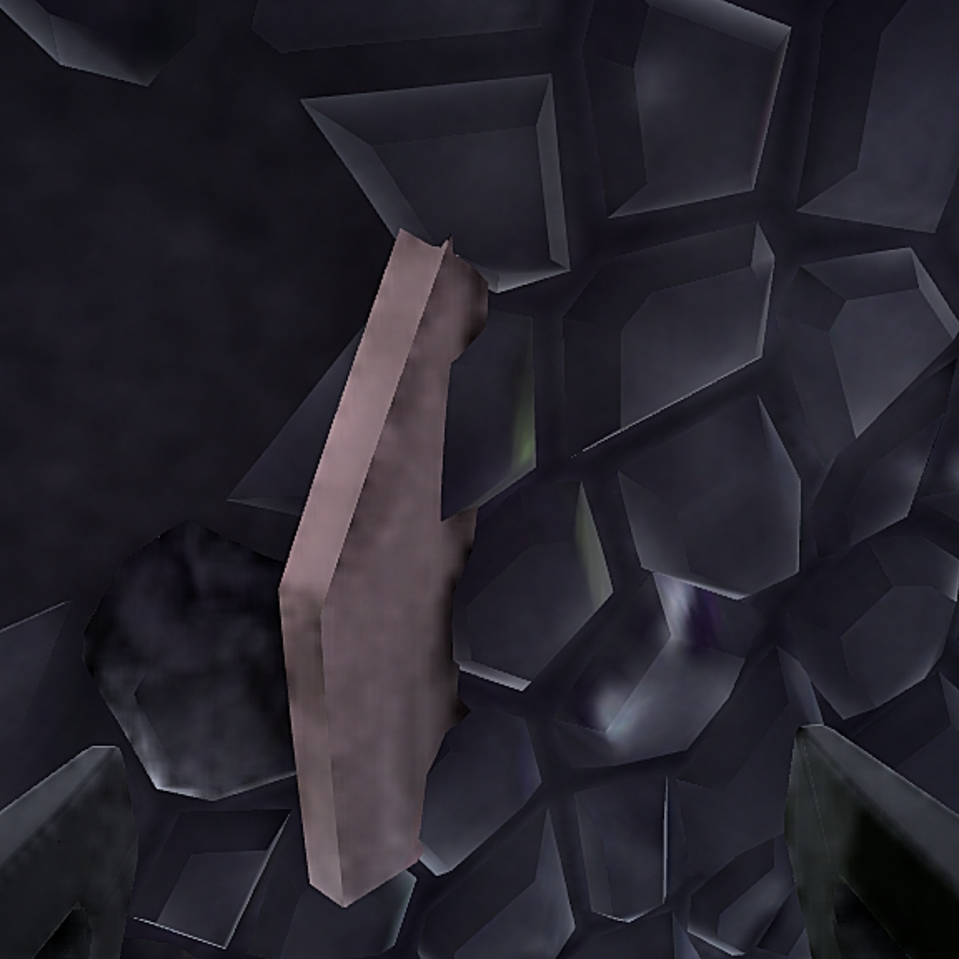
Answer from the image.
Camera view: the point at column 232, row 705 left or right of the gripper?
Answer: left
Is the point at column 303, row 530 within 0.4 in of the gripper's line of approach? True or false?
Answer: false
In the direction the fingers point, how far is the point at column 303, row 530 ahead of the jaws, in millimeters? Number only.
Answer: 42
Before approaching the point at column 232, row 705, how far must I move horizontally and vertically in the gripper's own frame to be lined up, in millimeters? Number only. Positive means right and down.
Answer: -34, 26
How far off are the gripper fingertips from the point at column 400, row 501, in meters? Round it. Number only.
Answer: 0.05
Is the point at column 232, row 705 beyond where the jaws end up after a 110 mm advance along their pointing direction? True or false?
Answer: false
